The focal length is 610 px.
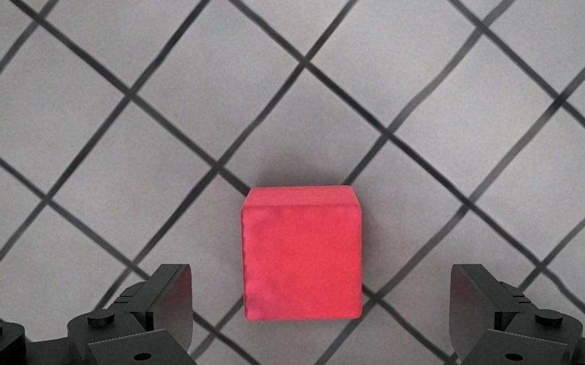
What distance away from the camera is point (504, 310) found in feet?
0.399

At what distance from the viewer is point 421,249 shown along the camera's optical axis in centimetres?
21.8

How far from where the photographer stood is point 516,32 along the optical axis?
20.5 centimetres

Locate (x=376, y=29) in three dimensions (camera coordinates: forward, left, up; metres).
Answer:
(0.206, -0.028, 0.052)

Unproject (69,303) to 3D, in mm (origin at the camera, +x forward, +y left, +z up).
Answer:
(223, 80, -44)

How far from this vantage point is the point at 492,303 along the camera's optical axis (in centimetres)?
12.6

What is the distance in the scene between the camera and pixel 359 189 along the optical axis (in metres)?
0.215

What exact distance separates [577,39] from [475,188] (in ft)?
0.200

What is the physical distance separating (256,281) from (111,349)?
0.304 feet

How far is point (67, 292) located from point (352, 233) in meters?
0.111

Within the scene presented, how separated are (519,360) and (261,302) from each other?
107mm

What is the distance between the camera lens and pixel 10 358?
0.106 m

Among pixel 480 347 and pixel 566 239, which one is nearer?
pixel 480 347

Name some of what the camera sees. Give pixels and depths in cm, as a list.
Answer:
- small pink cube (295, 223): 17.9 cm

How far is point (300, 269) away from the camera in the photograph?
0.182 m

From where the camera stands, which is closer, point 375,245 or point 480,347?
point 480,347

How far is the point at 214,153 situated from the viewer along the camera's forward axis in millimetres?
214

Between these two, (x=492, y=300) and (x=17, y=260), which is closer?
(x=492, y=300)
